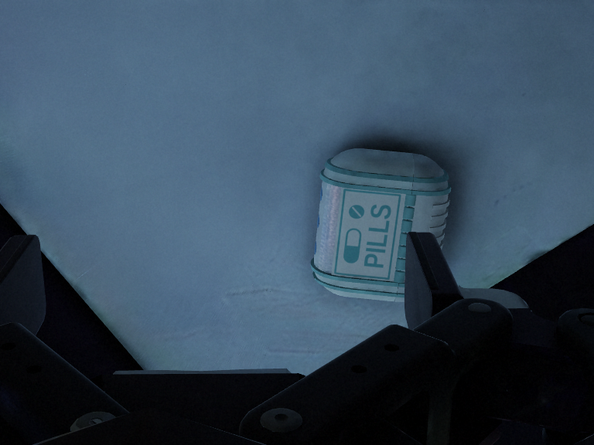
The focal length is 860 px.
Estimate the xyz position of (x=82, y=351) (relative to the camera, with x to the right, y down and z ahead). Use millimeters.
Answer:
(-82, 49, 326)

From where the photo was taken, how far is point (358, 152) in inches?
11.48

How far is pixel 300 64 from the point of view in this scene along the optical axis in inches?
11.64

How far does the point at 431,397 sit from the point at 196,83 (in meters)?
0.19

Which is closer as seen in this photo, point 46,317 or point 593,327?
point 593,327

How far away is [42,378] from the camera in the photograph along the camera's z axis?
12.7cm

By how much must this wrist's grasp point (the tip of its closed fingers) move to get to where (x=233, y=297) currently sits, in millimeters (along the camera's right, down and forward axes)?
(-7, 21, 109)

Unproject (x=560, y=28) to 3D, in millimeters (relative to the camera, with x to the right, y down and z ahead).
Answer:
(87, -64, 288)

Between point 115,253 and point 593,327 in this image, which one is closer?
point 593,327

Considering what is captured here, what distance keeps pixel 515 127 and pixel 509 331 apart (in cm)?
15.7

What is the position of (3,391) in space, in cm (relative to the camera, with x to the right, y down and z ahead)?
(-4.3, 2.5, 12.5)

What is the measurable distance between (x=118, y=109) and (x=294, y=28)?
68 millimetres

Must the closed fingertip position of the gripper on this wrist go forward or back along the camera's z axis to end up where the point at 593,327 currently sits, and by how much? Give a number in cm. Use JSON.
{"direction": "back", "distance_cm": 6.6}

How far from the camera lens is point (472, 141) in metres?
0.30

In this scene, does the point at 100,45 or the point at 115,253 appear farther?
the point at 115,253

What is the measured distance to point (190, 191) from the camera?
0.31 meters

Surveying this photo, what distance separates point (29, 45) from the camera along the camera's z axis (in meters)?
0.30

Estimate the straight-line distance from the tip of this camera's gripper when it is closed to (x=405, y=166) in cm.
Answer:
9.3

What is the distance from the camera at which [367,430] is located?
0.12 m

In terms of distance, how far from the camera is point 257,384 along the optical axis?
0.14 m

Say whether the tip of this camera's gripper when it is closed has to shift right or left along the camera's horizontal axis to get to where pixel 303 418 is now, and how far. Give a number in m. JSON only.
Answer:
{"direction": "right", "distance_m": 0.018}

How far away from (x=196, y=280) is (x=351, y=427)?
20.9 cm

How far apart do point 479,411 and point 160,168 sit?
17.9 cm

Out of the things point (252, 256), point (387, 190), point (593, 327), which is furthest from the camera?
point (252, 256)

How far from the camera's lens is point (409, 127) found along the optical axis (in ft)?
0.99

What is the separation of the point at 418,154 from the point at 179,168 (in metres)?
0.09

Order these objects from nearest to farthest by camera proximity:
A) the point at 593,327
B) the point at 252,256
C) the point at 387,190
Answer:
1. the point at 593,327
2. the point at 387,190
3. the point at 252,256
